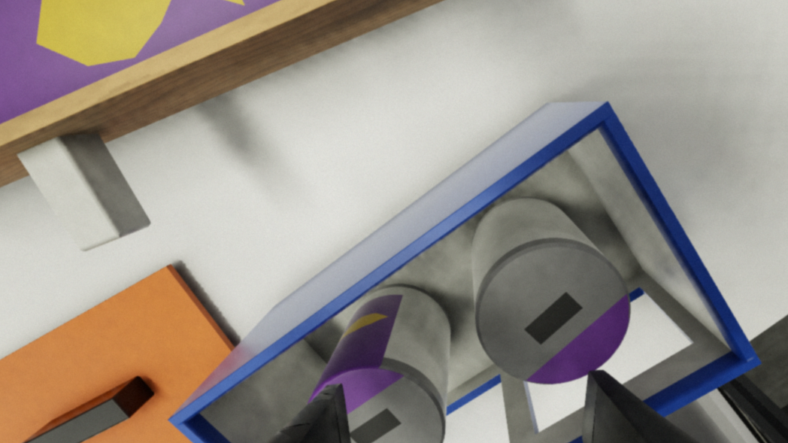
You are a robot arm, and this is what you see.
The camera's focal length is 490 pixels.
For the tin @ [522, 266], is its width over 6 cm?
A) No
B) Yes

A

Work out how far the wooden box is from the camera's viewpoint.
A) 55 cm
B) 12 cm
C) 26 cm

B

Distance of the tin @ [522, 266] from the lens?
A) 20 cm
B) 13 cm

B

